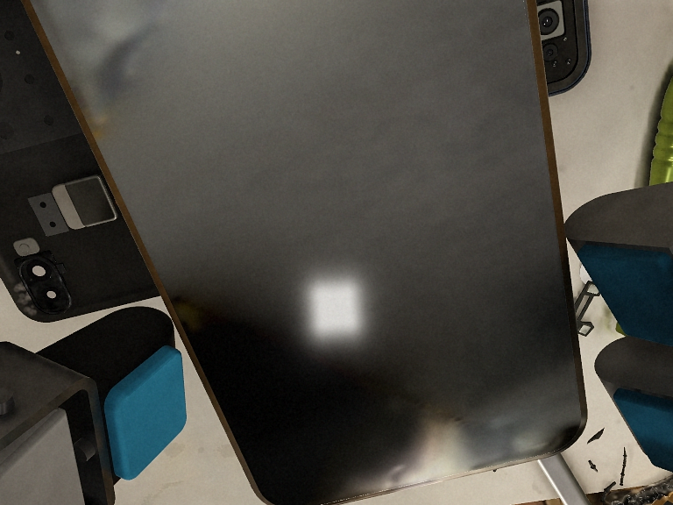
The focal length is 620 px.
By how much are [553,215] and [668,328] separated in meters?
0.028

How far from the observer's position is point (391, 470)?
5.53 inches

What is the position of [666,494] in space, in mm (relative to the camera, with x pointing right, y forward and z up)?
(139, 261, -102)

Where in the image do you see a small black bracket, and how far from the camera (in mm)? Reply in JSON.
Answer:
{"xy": [589, 288], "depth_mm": 217}

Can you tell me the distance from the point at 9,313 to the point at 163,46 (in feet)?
0.500

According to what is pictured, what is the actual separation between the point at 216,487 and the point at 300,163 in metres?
0.188

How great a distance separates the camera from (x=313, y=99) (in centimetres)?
10.3

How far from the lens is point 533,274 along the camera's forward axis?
11.9cm

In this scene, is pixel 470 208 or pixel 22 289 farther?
pixel 22 289

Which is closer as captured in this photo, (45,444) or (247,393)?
(45,444)

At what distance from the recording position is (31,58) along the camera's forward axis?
0.176 m

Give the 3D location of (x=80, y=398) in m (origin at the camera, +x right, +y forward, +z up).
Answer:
(-0.043, 0.105, -0.025)

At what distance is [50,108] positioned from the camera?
0.598ft

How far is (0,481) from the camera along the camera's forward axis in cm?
8.9

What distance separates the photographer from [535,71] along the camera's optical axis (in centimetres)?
10.2

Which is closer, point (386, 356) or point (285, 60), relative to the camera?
point (285, 60)

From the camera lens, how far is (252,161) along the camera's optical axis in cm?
10.7
